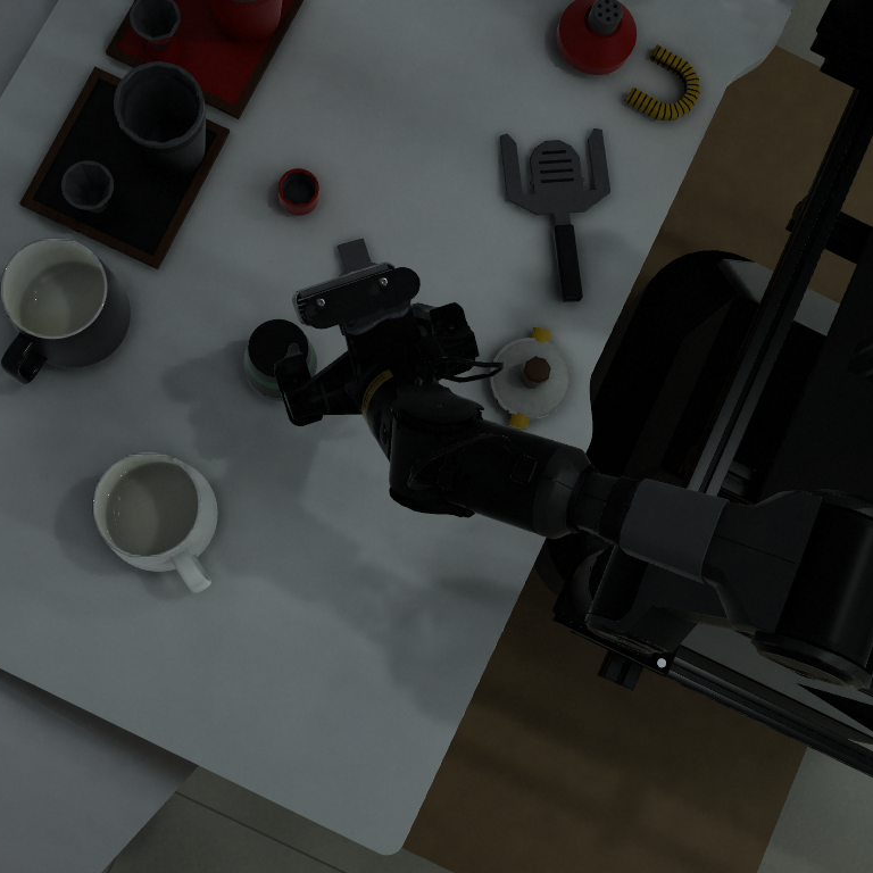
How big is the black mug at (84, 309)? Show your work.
True size ~ 10.2 cm
Edges: (5, 311), (130, 309)
Apparent size = sqrt((130 - 5)**2 + (311 - 309)**2) = 125 px
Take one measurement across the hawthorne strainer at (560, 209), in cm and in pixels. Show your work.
True size ~ 15.3 cm
Edges: (552, 139), (571, 302)
Apparent size = sqrt((571 - 552)**2 + (302 - 139)**2) = 164 px
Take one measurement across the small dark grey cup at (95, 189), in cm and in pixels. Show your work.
True size ~ 3.8 cm
Edges: (77, 207), (111, 175)
Apparent size = sqrt((111 - 77)**2 + (207 - 175)**2) = 47 px
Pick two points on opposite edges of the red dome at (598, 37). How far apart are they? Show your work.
True size ~ 7.1 cm
Edges: (556, 37), (636, 37)
Apparent size = 636 - 556 = 80 px
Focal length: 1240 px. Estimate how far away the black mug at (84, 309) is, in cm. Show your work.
Distance = focal length * true size / apparent size = 1240 * 10.2 / 125 = 101.2 cm
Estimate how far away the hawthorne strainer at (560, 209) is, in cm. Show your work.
Distance = focal length * true size / apparent size = 1240 * 15.3 / 164 = 115.7 cm
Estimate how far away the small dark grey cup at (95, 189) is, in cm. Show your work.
Distance = focal length * true size / apparent size = 1240 * 3.8 / 47 = 100.3 cm
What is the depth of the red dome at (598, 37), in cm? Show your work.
Distance = focal length * true size / apparent size = 1240 * 7.1 / 80 = 110.0 cm
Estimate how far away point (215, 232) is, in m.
1.080
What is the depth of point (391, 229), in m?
1.095
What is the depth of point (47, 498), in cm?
103.2
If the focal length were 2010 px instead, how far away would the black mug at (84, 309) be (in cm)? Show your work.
Distance = focal length * true size / apparent size = 2010 * 10.2 / 125 = 164.0 cm
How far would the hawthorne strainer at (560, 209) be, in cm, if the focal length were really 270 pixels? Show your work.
Distance = focal length * true size / apparent size = 270 * 15.3 / 164 = 25.2 cm
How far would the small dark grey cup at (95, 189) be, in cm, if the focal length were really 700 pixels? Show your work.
Distance = focal length * true size / apparent size = 700 * 3.8 / 47 = 56.6 cm
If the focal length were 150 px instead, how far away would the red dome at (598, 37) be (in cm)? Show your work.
Distance = focal length * true size / apparent size = 150 * 7.1 / 80 = 13.3 cm
